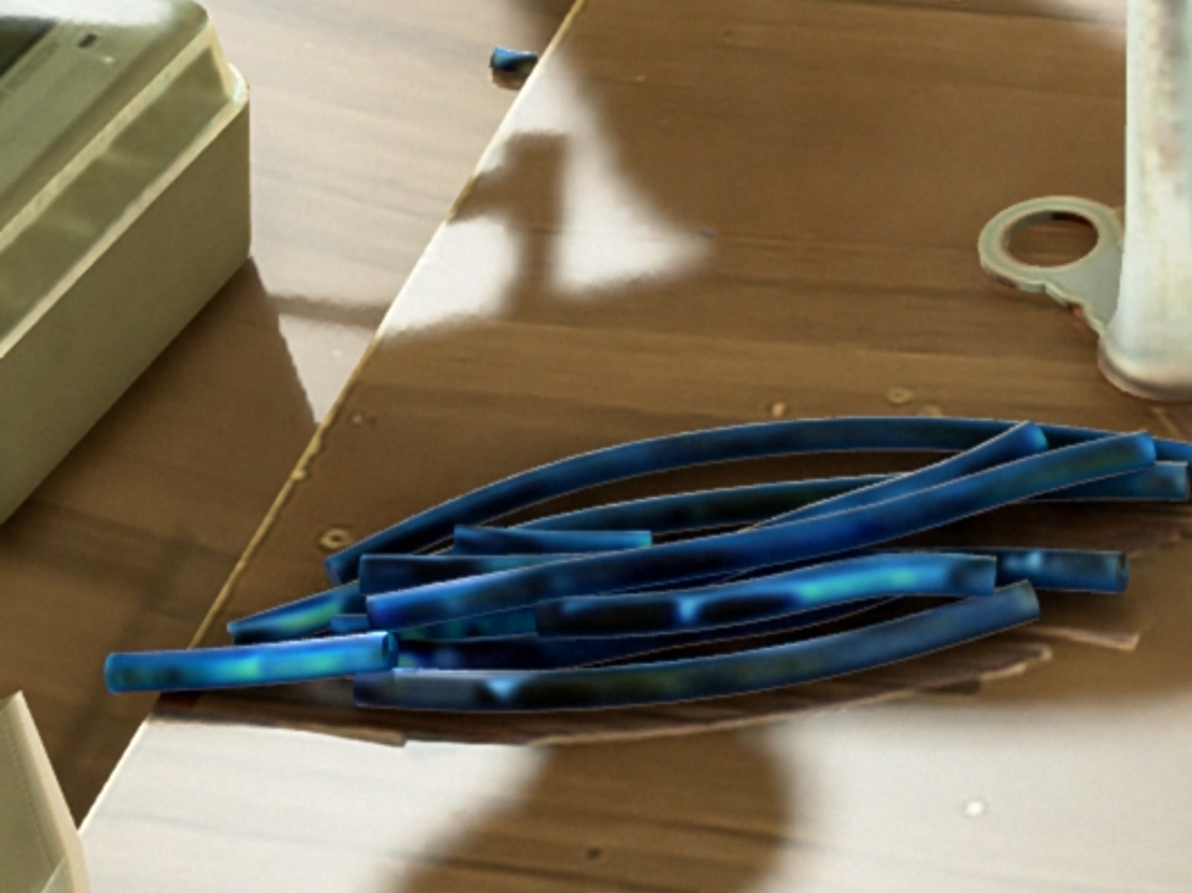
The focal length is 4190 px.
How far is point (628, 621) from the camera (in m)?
0.571
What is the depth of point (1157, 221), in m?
0.598
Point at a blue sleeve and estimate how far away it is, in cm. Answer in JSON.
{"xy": [938, 628], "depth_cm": 56.9}
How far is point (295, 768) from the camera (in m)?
0.570
